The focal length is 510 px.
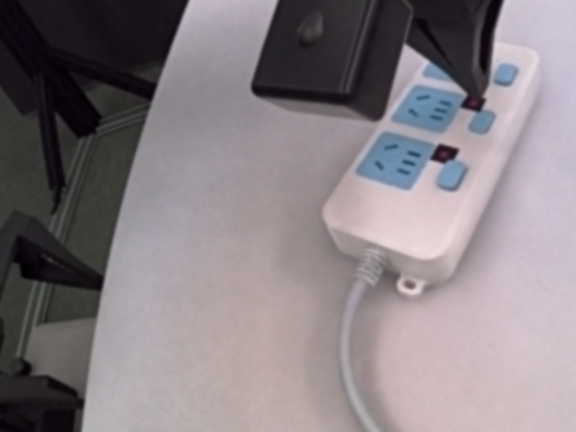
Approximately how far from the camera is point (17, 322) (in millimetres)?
1268

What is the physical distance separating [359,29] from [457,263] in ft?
0.489

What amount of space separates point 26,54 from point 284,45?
1490mm

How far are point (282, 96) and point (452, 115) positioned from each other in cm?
14.9

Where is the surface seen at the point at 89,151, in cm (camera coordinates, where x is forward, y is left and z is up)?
(156.5, 64.6, 20.6)

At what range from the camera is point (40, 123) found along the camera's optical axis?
1.427 m

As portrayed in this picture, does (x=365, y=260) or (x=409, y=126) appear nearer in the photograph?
(x=365, y=260)

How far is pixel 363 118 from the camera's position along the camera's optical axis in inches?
5.89

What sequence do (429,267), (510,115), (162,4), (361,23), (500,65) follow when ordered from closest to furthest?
(361,23) < (429,267) < (510,115) < (500,65) < (162,4)

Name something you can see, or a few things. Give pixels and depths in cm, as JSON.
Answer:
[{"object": "white power strip", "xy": [434, 141], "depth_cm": 26.2}]

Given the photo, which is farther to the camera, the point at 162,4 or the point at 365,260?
the point at 162,4

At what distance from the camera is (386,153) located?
0.268 m

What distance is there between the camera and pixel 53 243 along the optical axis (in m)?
0.340

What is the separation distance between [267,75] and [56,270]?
0.289 m

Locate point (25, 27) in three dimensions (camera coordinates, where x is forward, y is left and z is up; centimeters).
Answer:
(130.2, 78.8, 54.5)

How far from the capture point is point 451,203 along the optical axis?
0.776 ft

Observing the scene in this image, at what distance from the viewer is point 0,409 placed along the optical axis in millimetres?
299

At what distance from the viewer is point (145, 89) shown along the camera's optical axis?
1.497 m
